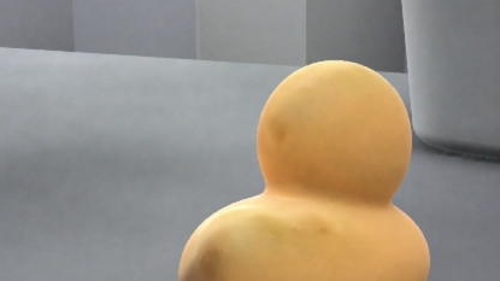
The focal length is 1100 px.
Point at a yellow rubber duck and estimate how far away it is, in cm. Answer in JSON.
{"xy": [319, 128], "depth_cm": 26.3}
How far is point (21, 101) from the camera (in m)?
0.613
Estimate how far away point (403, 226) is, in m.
0.271
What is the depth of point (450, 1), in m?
0.438
